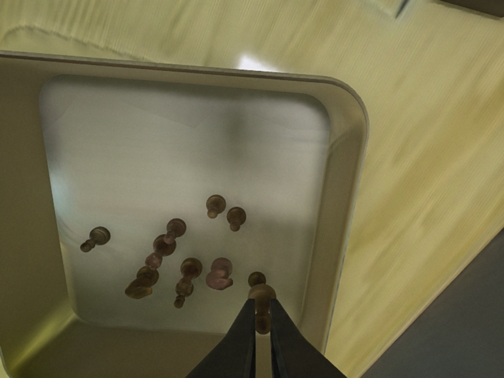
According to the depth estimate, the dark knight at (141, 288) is 16.9 centimetres from the camera.
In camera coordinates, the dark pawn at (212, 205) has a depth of 16.2 centimetres.
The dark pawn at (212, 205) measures 1.2 centimetres across.
